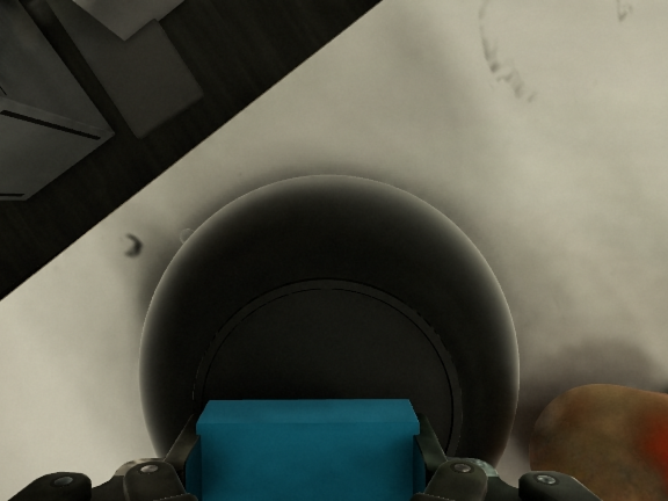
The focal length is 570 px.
sensor-to-pixel [145, 299] distance (m) ... 0.264
pixel [309, 478] camera depth (m) ... 0.164
measured depth of pixel [547, 26] (m) ... 0.254
